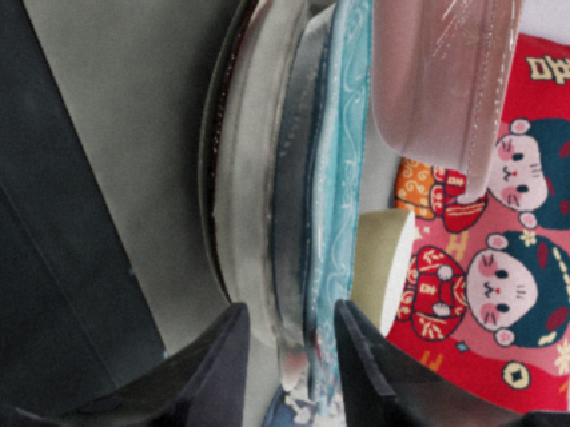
Quick one: depth of the plate at (x=247, y=11) in cm?

~16.4 cm.

does the point at (x=430, y=412) sit further than 3 cm away from the lens

Yep.

Give an estimate of the distance between the plate at (x=247, y=11) and the point at (x=293, y=310). (Unit: cm)

~11.1 cm.

In this picture, how far from the camera is the point at (x=499, y=274) in cm?

~60.6 cm.

